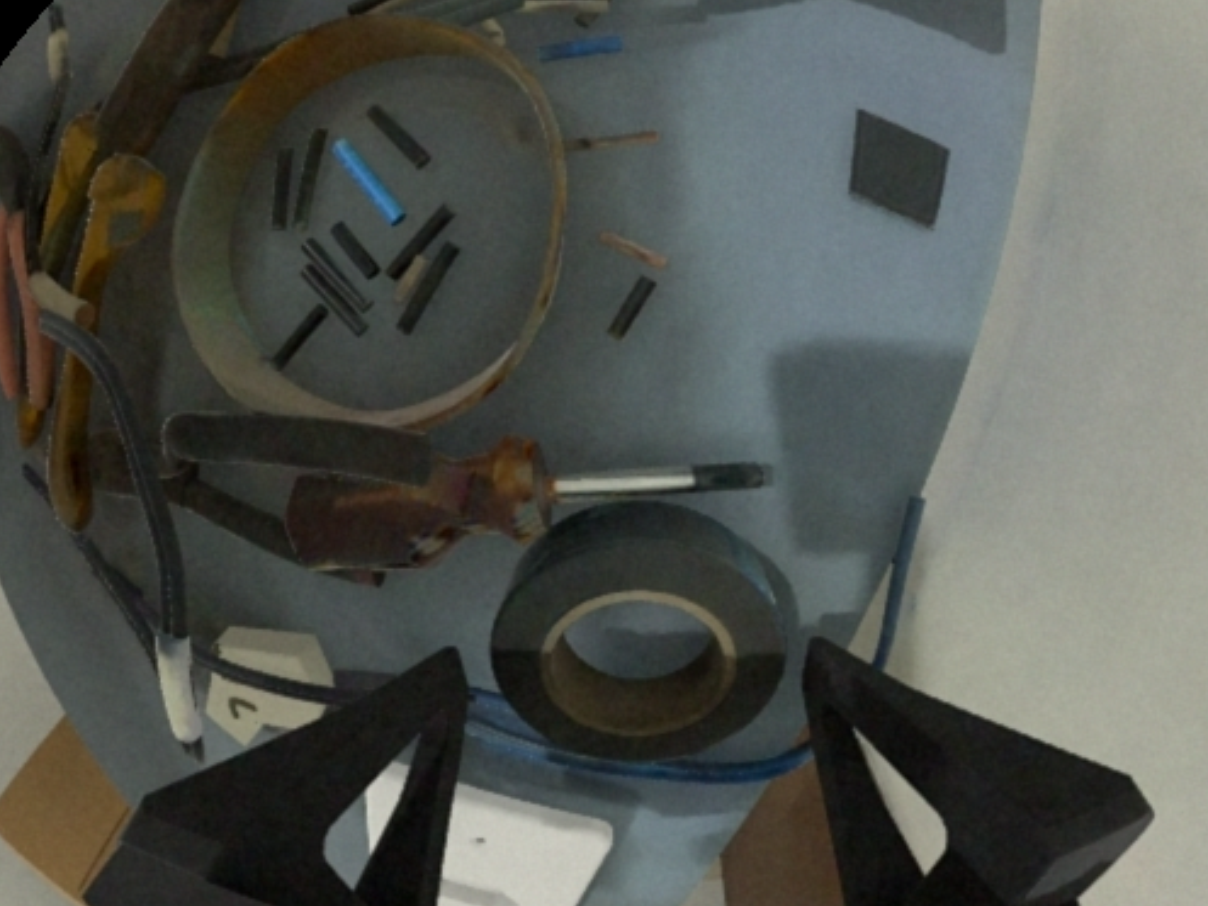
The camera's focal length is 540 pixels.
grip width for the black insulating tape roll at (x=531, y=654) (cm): 6.1
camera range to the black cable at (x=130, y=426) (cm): 5.4
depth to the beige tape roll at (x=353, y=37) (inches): 2.3
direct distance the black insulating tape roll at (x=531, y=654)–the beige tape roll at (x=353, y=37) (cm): 12.9
